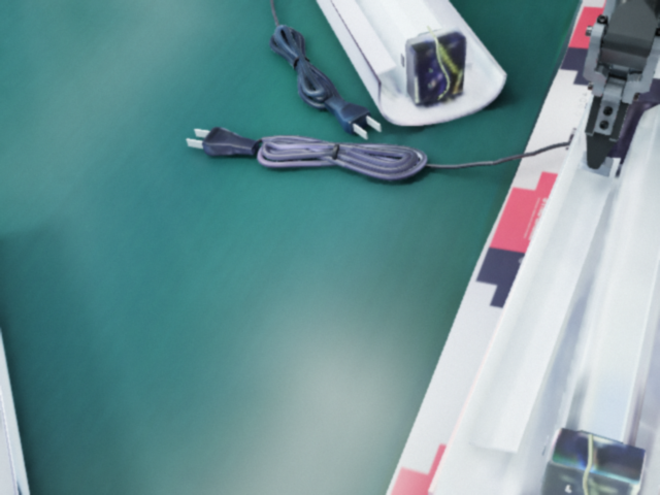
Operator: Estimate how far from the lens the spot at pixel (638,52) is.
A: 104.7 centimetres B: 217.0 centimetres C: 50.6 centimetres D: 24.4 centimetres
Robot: C
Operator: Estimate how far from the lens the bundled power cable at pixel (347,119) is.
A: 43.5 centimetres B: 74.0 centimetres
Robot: B
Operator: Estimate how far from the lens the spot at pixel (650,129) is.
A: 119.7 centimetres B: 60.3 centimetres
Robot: B
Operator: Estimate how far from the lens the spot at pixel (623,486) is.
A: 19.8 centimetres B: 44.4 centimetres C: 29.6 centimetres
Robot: B
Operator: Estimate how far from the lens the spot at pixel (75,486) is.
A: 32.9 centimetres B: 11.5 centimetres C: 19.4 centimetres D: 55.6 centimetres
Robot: D
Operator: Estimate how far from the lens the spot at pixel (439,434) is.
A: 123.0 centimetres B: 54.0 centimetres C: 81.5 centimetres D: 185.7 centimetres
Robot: B
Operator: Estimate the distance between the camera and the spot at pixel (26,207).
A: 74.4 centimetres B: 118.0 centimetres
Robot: A
